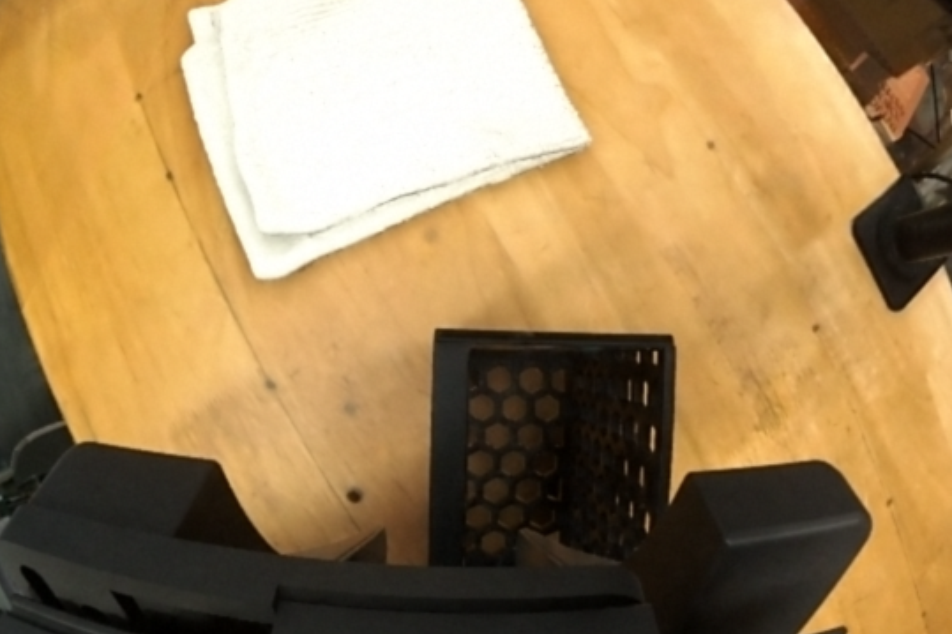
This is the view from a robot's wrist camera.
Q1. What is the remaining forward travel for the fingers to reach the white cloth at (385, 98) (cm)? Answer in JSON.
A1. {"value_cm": 21.9}

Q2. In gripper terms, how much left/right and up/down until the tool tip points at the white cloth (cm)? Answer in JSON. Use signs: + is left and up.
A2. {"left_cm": 4.1, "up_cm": 10.1}

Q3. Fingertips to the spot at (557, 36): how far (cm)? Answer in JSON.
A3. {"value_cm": 30.0}

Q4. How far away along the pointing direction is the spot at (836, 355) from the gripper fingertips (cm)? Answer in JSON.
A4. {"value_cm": 15.6}

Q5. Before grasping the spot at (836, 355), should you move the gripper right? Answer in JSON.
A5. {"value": true}

